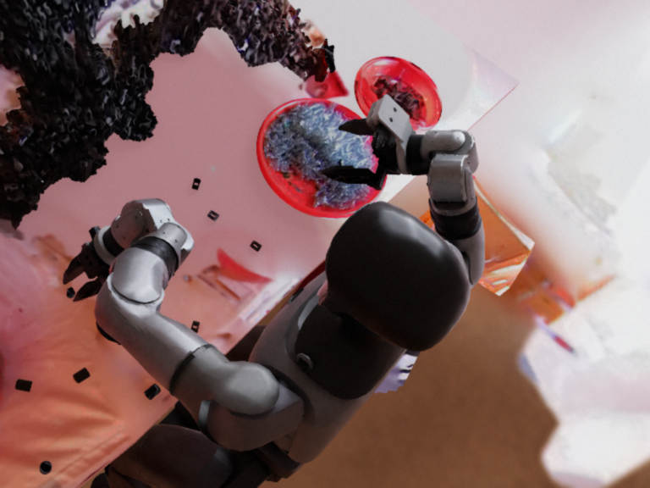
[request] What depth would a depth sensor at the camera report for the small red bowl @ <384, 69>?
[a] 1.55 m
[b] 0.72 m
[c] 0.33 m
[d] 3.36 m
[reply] a
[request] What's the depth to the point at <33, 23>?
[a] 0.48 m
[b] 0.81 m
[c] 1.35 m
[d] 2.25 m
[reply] c
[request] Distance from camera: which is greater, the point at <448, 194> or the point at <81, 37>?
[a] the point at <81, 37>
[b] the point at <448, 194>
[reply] a
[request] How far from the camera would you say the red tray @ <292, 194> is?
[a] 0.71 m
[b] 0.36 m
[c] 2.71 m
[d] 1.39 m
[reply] d
